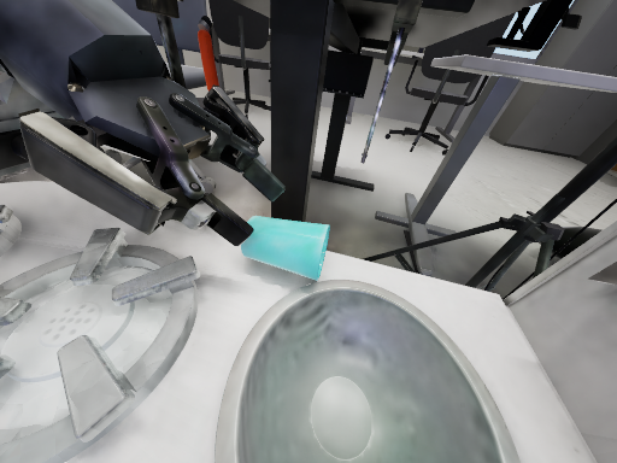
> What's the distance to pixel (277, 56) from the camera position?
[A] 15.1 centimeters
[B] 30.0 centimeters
[B] 30.0 centimeters
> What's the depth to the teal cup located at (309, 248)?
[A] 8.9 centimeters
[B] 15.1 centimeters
[B] 15.1 centimeters
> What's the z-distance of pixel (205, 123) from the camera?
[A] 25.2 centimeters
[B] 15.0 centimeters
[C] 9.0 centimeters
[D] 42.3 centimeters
[B] 15.0 centimeters
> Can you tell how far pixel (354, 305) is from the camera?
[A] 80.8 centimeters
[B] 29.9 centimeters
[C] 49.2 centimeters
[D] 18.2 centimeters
[D] 18.2 centimeters
